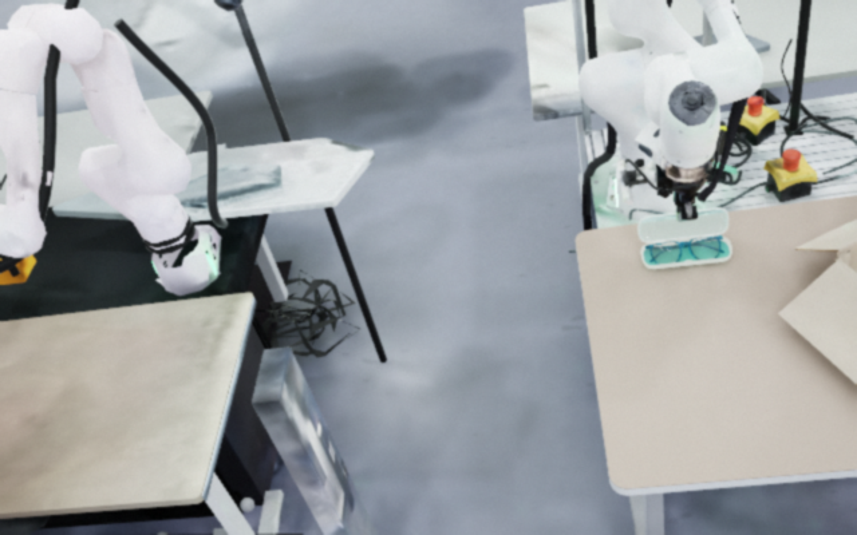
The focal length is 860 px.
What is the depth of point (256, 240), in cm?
224.2
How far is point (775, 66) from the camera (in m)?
2.263
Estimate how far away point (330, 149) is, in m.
2.152
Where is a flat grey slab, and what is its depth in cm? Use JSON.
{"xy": [230, 189], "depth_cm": 208.4}
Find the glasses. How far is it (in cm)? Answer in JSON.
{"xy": [699, 250], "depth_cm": 160.3}
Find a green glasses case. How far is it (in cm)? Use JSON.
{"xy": [711, 217], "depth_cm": 161.9}
